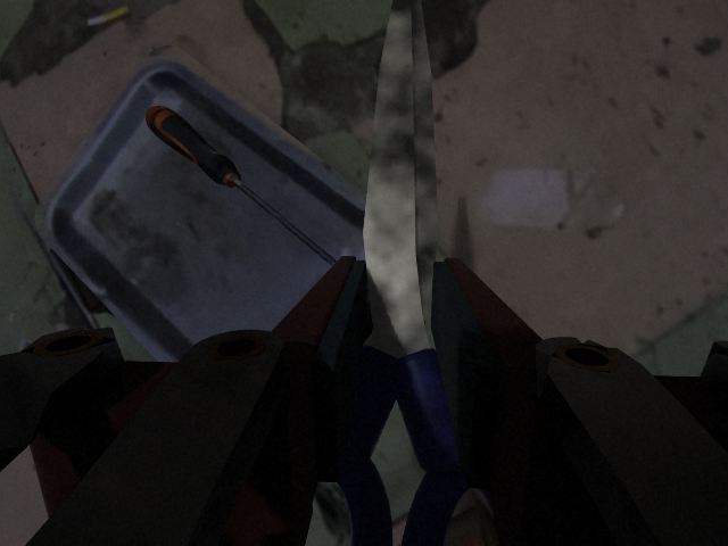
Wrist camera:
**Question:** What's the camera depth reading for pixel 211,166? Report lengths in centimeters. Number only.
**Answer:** 33.6

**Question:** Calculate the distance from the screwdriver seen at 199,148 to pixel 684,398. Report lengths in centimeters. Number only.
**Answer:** 36.8

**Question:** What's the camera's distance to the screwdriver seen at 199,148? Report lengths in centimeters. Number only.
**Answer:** 34.2

